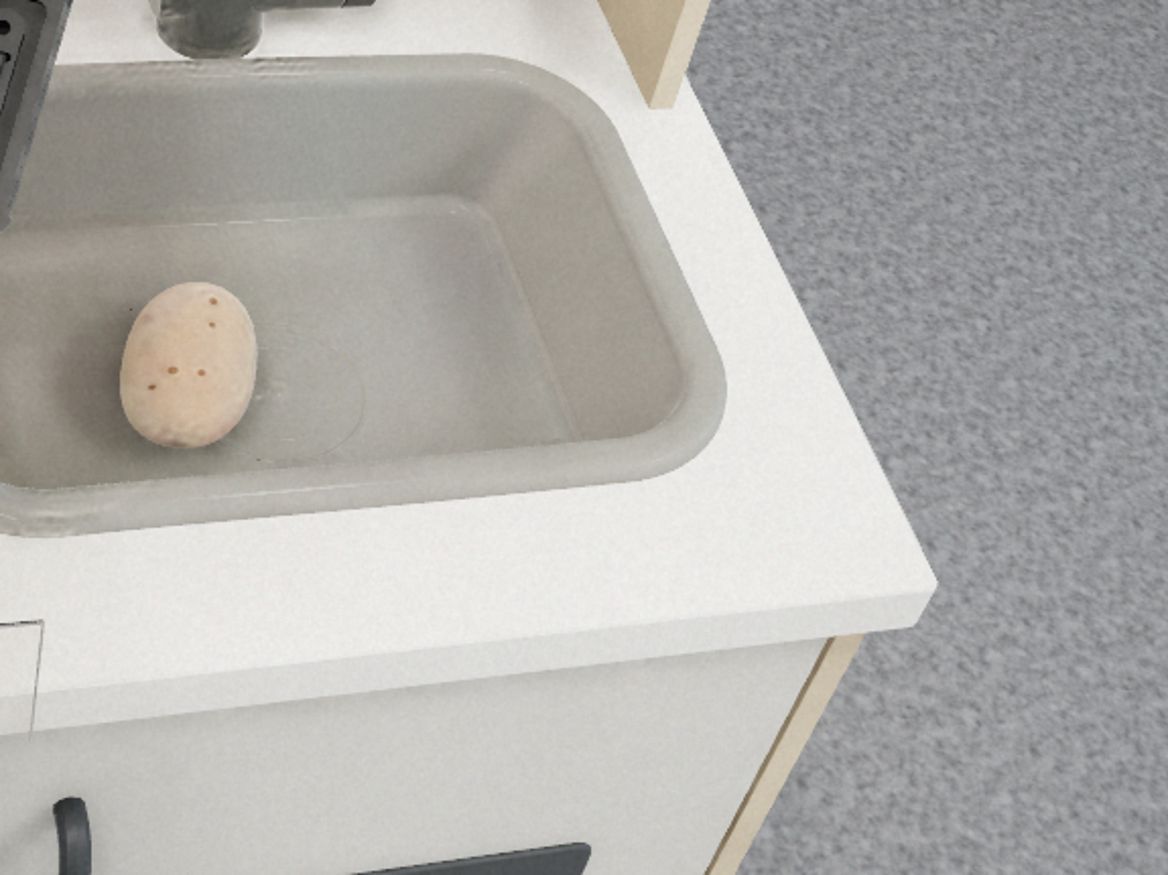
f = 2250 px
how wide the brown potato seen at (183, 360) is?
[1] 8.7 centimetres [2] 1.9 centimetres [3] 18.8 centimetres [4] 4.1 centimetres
4
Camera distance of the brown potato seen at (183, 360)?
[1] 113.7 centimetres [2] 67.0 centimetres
2
